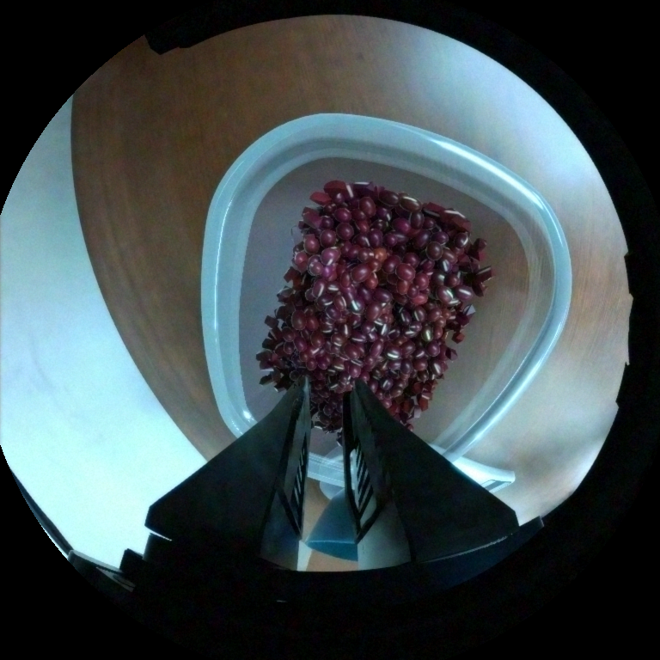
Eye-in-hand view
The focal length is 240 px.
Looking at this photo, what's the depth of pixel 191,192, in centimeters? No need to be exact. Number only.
13
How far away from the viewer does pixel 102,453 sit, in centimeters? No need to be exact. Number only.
19
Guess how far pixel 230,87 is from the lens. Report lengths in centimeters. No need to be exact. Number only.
9
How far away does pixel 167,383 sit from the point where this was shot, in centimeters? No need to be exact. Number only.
26
